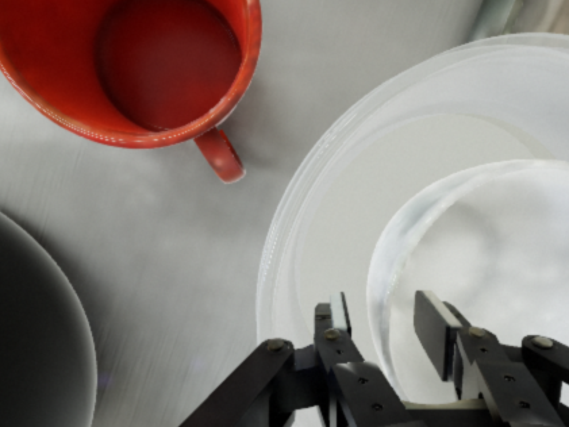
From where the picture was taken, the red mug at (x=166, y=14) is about 19.5 centimeters away.
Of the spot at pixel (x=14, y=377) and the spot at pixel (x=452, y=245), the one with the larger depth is the spot at pixel (x=452, y=245).
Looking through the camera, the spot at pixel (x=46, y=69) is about 14.2 centimeters away.
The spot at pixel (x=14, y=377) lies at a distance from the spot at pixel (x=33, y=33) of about 12.8 centimeters.
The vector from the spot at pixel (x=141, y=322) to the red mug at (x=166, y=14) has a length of 18.1 centimeters.
